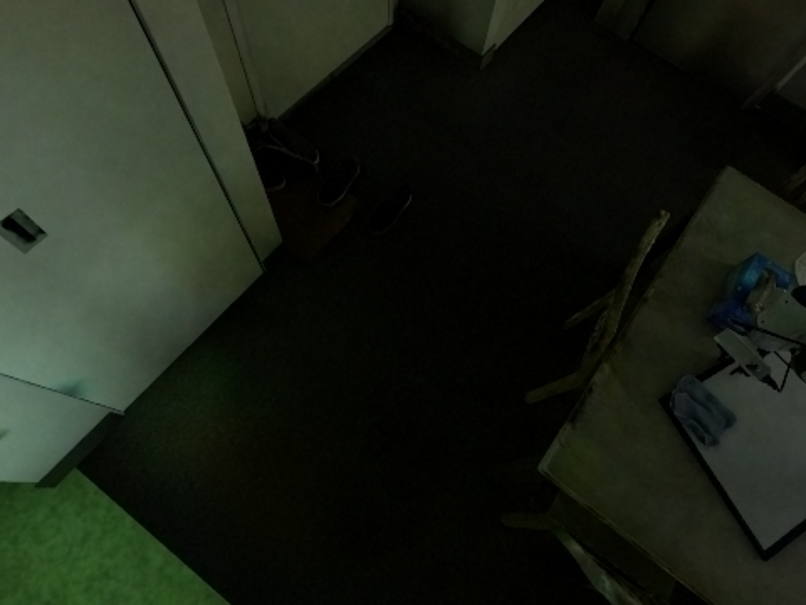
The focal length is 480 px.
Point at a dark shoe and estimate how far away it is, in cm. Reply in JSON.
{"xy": [303, 148], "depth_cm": 225.5}
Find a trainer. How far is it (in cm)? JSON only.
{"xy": [382, 222], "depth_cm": 216.6}
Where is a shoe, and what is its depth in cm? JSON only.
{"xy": [281, 162], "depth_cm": 215.2}
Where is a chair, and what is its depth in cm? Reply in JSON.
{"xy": [615, 303], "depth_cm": 122.0}
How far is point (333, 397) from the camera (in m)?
1.920
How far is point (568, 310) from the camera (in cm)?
218.5
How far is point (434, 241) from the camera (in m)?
2.232
